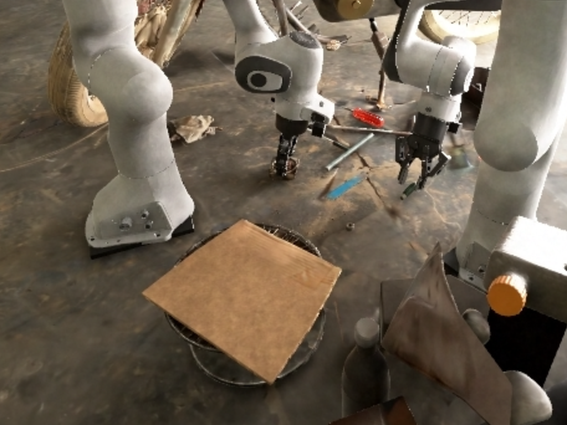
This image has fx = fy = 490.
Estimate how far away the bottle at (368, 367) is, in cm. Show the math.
Actual size: about 5.4 cm
Edge pixels: (343, 367), (387, 367)
Size in the image = 387 - 343 = 44 px
Distance = focal length * actual size / size in the image = 490 * 5.4 / 44 = 60.1 cm
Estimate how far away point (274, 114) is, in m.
1.441
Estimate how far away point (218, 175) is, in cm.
120.6
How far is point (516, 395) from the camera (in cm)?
51.4
